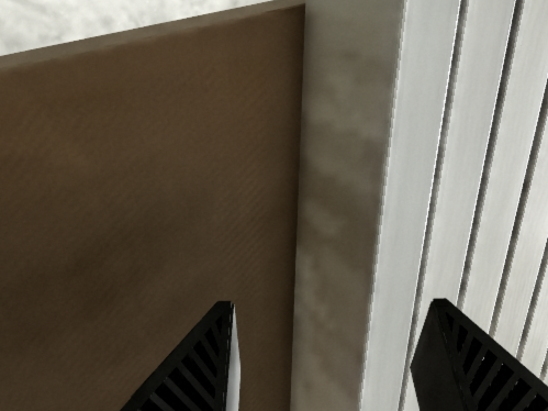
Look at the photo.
The spot at [316, 142] appears at a camera distance of 17 centimeters.
Between the spot at [316, 142] and the profile near [339, 391], the distance is 9 centimeters.
The profile near [339, 391] lies at roughly 19 centimeters from the camera.
